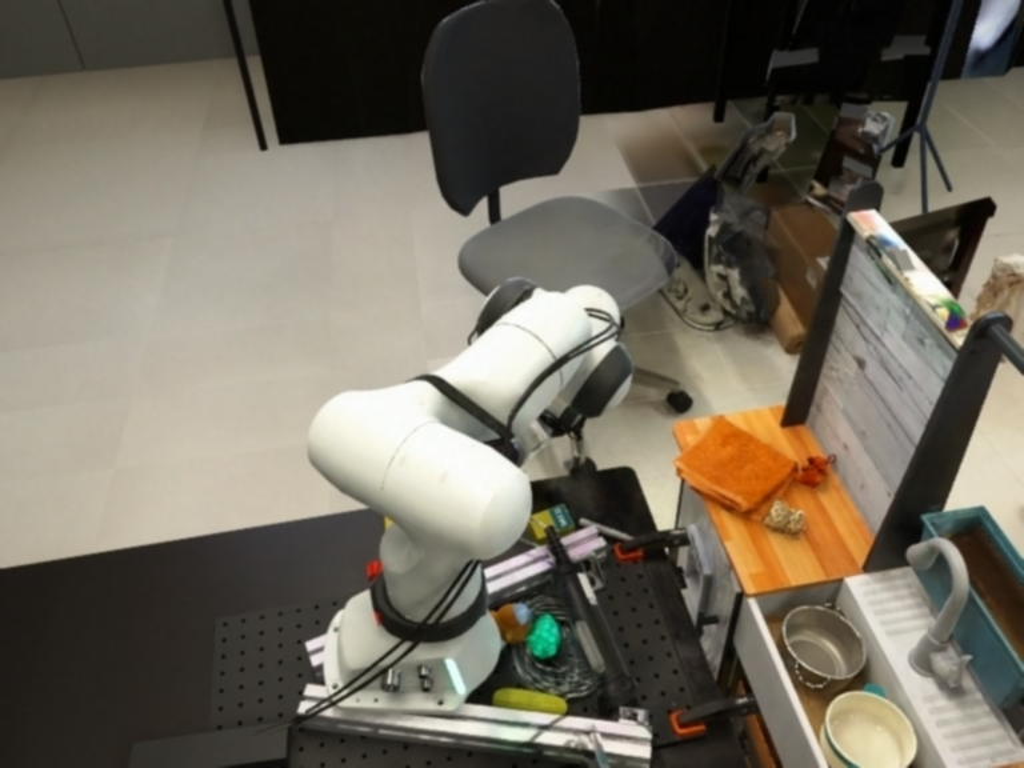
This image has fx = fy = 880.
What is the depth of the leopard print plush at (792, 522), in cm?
143.0
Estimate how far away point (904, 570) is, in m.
1.43
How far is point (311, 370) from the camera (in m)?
2.74
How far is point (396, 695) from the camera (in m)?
1.07
